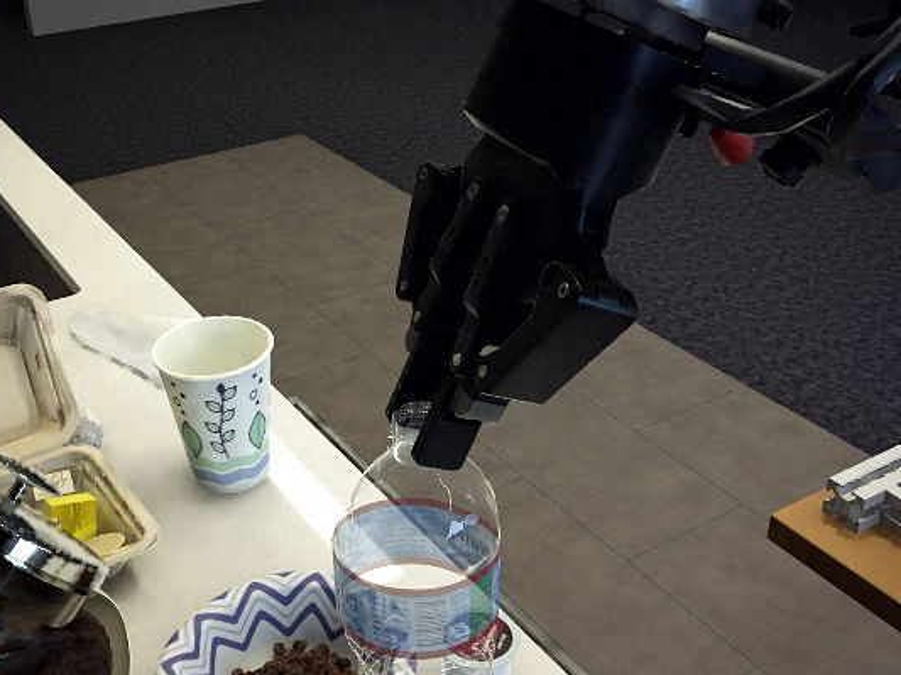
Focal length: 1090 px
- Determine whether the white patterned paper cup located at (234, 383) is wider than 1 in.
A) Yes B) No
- A) Yes
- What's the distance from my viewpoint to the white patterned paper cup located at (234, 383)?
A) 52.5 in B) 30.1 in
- B) 30.1 in
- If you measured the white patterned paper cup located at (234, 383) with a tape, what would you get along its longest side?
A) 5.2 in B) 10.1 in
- A) 5.2 in
